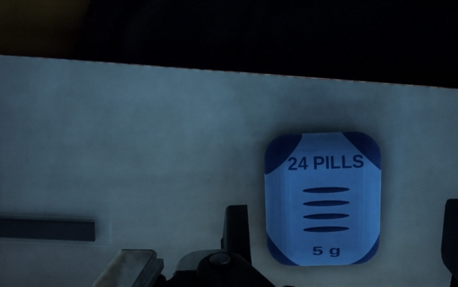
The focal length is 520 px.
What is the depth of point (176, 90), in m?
0.202
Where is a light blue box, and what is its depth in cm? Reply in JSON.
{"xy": [320, 171], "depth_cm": 18.5}
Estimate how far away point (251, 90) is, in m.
0.201
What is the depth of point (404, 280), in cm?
21.6
